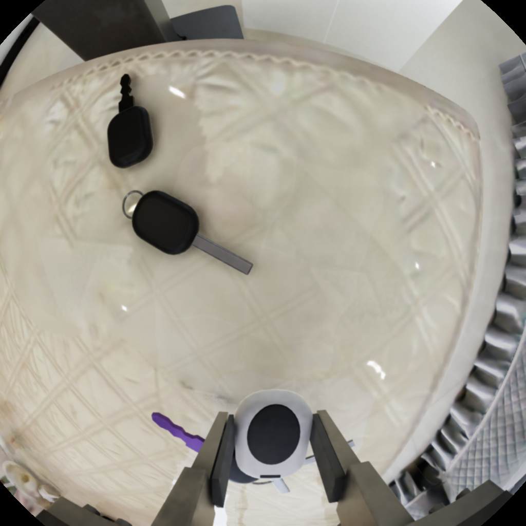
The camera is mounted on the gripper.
Gripper needs to go left or right to reach the black key fob at (152,215)? -> left
Looking at the wrist feed, should the fingers be moved up or down to point at the black key fob at (152,215)? -> up
